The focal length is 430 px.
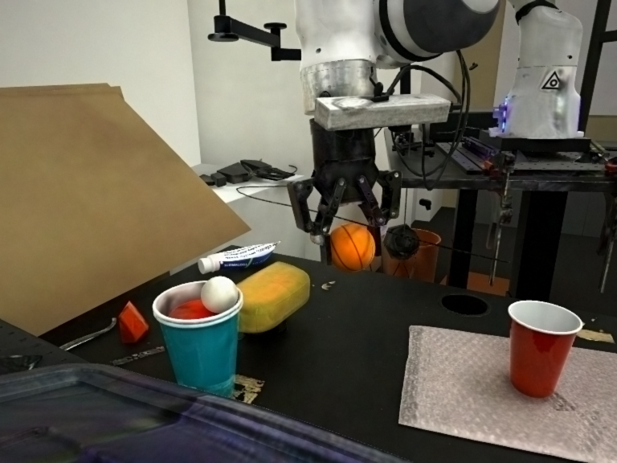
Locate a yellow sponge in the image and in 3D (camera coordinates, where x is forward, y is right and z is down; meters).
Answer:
(283, 295), at (0.581, -0.033, 0.087)

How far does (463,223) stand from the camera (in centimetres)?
172.2

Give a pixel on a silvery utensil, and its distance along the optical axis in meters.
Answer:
(71, 345), 0.592 meters

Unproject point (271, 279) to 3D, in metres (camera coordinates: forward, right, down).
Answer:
(0.619, -0.053, 0.069)

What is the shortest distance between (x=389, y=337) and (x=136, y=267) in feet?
1.397

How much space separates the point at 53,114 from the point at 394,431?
79.8 cm

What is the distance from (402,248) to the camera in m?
1.172

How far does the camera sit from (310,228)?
490mm

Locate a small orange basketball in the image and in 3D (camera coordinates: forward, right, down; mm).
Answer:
[345,255], at (498, 43, 28)

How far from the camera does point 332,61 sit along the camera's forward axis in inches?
17.61

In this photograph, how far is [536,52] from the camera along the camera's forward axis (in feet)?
2.779

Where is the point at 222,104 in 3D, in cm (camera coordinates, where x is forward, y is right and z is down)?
(185.7, -37.6, -55.2)

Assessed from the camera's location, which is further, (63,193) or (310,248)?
(310,248)

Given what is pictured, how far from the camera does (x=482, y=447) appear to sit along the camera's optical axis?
425mm

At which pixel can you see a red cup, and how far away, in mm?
(537, 369), 466 mm

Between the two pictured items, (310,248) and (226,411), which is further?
(310,248)

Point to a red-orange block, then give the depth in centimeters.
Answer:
[131, 323], 60.7 centimeters

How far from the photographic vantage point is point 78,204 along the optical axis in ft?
2.353

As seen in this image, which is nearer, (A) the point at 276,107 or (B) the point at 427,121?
(B) the point at 427,121

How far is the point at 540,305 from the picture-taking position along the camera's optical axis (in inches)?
19.91

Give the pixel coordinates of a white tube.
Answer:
[223,259]

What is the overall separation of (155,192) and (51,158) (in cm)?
18.4

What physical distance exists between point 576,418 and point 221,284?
1.329 feet
